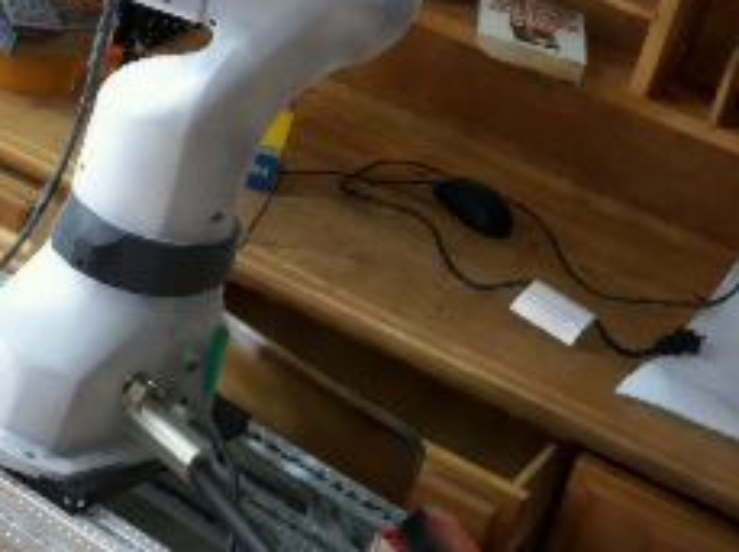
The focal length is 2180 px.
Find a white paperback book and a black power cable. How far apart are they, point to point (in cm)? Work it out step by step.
White paperback book: pixel (511, 40), depth ≈ 209.4 cm
Black power cable: pixel (566, 327), depth ≈ 189.4 cm
Difference across the image ≈ 24.4 cm
Depth difference = 209.4 − 189.4 = 20.0 cm
Straight-line distance = √(difference across the image² + depth difference²) = √(24.4² + 20.0²) = 31.5 cm
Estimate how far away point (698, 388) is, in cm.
184.9
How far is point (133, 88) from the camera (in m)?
1.432
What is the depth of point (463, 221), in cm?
210.3
